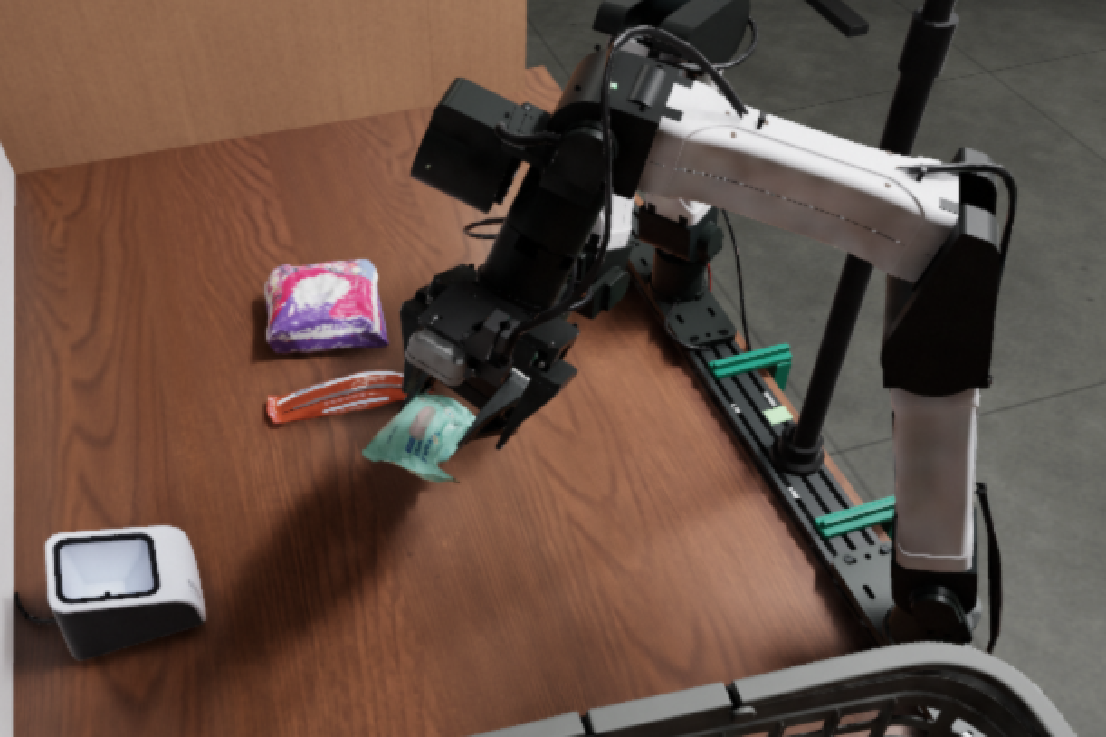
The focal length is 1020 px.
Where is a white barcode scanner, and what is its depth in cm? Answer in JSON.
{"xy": [109, 602], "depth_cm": 88.9}
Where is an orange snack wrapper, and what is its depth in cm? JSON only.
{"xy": [355, 397], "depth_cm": 113.9}
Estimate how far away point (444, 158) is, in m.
0.661
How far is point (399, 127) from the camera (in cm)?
155.8
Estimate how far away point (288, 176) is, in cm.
147.4
